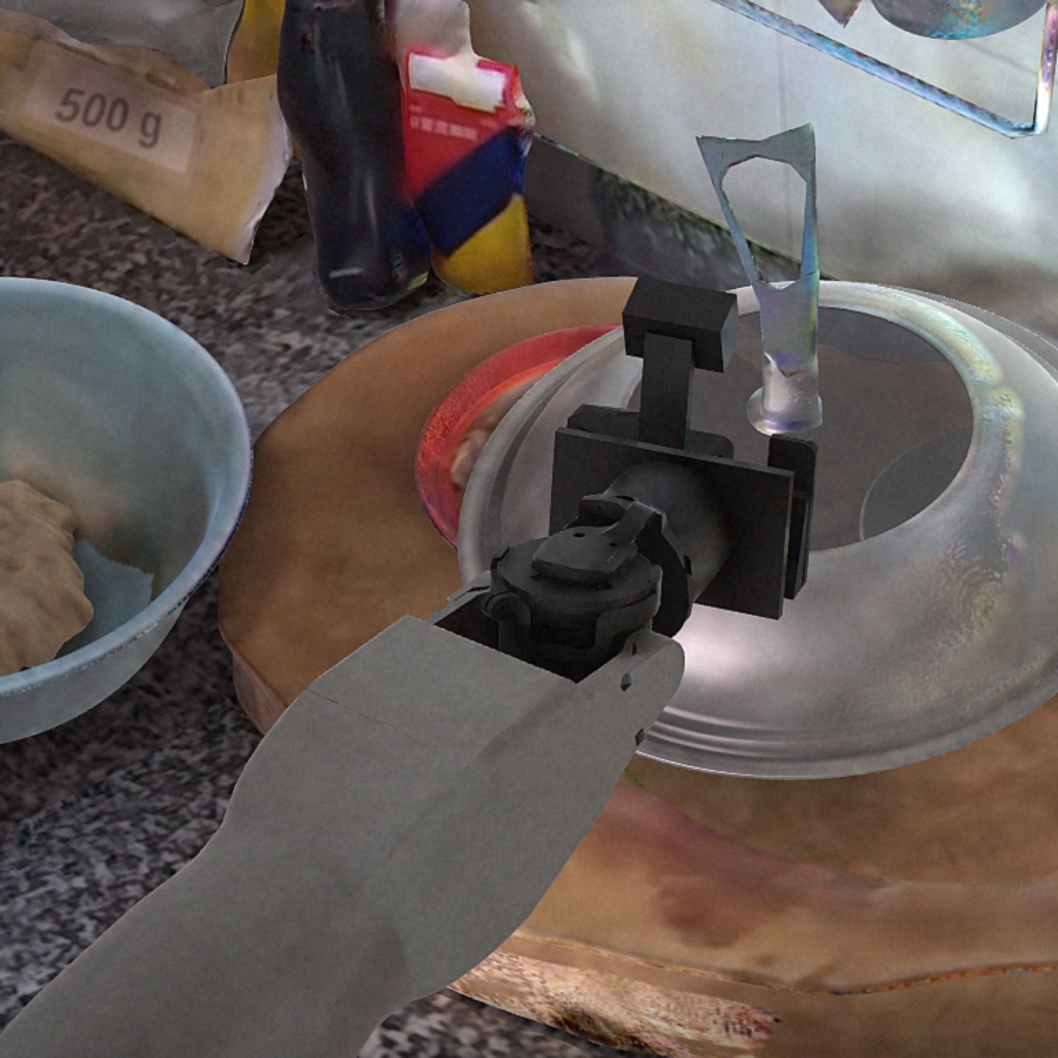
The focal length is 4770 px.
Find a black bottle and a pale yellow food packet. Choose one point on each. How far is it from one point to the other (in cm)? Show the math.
Black bottle: at (357, 92), depth ≈ 241.6 cm
Pale yellow food packet: at (153, 142), depth ≈ 253.6 cm
Gap across the image ≈ 11.8 cm
Depth gap = 253.6 − 241.6 = 12.0 cm
Distance = √(gap across the image² + depth gap²) = √(11.8² + 12.0²) = 16.8 cm
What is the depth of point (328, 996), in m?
1.725
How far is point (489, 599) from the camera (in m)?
1.835
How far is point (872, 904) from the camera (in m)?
2.077
